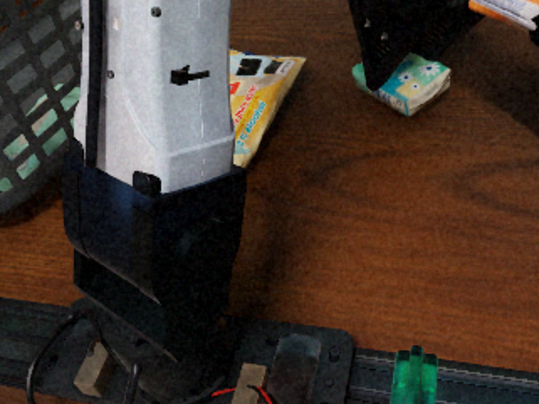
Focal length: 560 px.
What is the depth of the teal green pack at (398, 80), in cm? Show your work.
Physical size ≈ 5.4 cm
Edges: (385, 103), (415, 53)
Size in pixels = √((415 − 385)² + (103 − 53)²) = 58 px
Distance = focal length × physical size ÷ size in pixels = 560 × 5.4 ÷ 58 = 52.1 cm
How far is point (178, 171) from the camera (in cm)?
23.6
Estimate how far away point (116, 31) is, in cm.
21.6
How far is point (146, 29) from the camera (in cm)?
21.1
